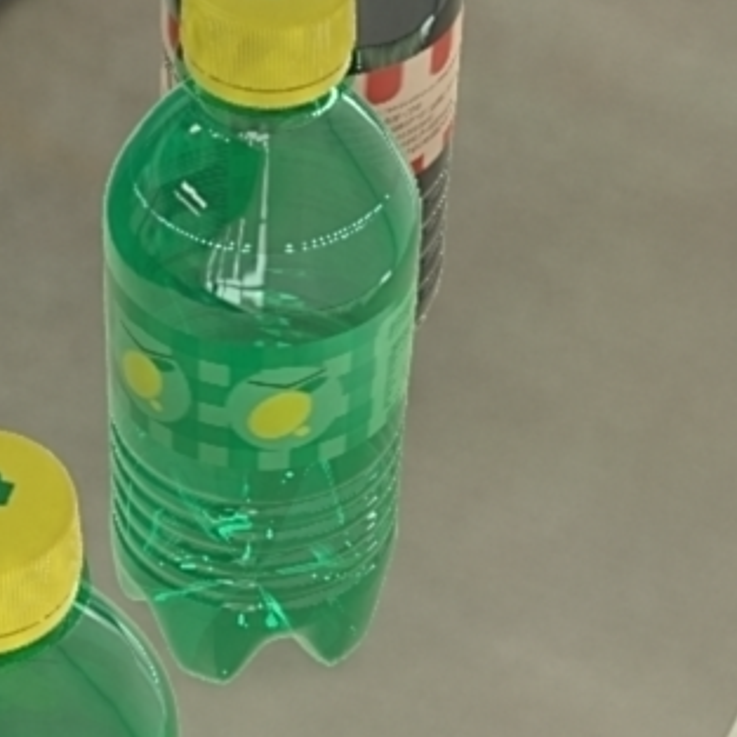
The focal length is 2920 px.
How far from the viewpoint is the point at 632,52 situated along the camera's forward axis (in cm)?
74.3

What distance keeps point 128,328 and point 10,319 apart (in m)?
0.138

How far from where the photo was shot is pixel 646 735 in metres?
0.588

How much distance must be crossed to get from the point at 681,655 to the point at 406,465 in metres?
0.076

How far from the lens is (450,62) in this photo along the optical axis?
593 mm

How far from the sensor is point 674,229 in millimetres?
696

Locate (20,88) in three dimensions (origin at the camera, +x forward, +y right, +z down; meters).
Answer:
(0.722, -0.086, -0.069)

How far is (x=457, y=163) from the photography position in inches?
27.94

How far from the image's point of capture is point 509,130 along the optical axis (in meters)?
0.719

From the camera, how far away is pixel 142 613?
1.981ft

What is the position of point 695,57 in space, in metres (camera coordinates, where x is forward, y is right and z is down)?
(0.743, 0.083, -0.078)

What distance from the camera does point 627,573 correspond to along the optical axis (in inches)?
24.34

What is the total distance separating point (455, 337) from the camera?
667mm

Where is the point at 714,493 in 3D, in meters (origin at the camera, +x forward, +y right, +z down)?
(0.636, 0.075, 0.027)
